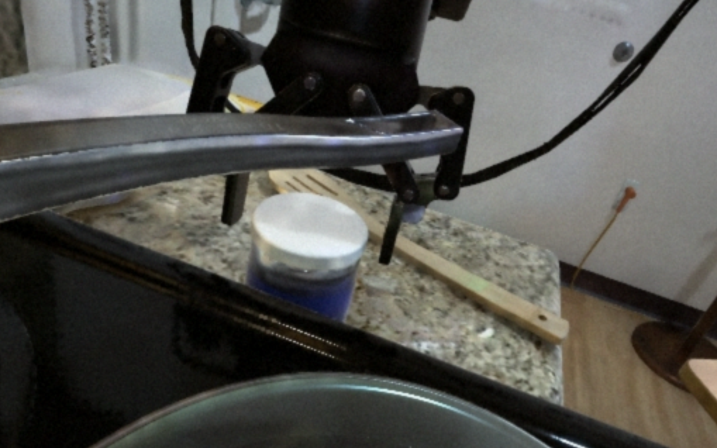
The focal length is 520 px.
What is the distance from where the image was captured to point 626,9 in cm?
162.7

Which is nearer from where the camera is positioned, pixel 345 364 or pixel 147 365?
pixel 147 365

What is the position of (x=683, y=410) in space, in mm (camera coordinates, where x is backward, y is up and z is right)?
(-1608, -592, 1032)

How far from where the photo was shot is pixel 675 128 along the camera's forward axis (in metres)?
1.72

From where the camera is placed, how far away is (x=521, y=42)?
176.1 centimetres

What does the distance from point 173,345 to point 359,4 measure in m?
0.17

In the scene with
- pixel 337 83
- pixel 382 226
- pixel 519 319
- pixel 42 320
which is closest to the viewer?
pixel 42 320

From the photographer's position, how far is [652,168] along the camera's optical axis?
179.7cm

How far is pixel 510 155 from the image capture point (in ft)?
6.35

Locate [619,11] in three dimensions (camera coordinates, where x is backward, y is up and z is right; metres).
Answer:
(-1.636, 0.663, 0.817)

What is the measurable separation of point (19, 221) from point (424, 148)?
218 millimetres

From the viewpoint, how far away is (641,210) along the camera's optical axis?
73.59 inches

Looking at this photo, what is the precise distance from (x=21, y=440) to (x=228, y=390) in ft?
0.27

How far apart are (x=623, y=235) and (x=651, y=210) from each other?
0.13 meters

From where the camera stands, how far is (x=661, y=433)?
150.4cm

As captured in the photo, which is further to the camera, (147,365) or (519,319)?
(519,319)

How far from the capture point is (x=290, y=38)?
27.0 cm

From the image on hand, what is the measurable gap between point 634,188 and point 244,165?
6.444 ft

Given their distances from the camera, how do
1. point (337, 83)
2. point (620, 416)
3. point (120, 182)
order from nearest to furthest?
point (120, 182) < point (337, 83) < point (620, 416)

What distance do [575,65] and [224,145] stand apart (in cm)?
182.7

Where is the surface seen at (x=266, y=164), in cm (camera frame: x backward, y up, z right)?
(-16.8, 1.9, -2.9)

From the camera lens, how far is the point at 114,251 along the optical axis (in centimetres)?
27.2

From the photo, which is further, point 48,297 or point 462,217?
point 462,217
